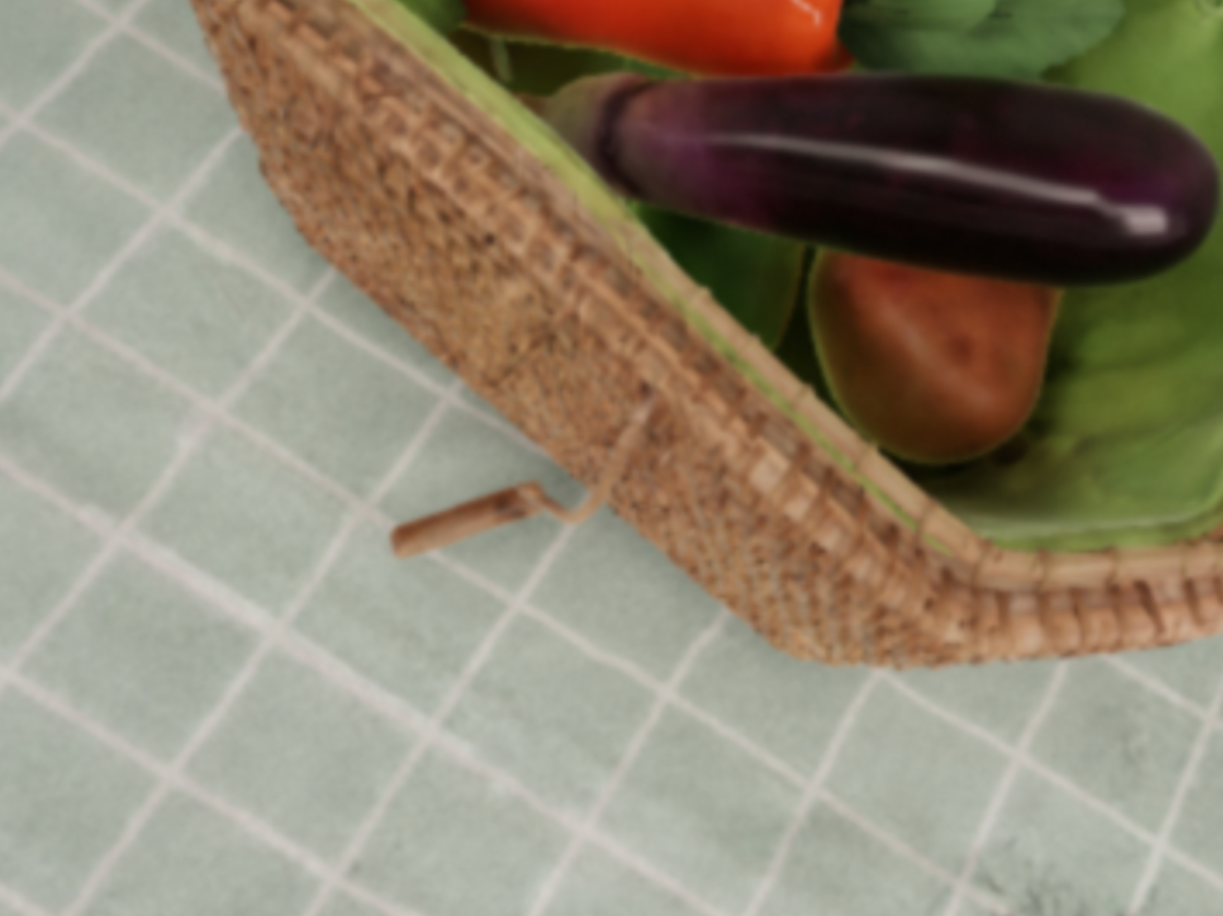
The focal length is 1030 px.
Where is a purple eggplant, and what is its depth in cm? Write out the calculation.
Position in the image: (1096, 171)
Endpoints: (853, 255), (877, 72)
Span in the image = √((877 − 853)² + (255 − 72)²) = 185 px
Real span ≈ 3.9 cm
Distance = focal length × real span / span in the image = 1030 × 3.9 / 185 = 21.7 cm
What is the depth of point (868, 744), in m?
0.283
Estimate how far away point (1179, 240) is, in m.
0.215
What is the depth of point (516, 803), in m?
0.263
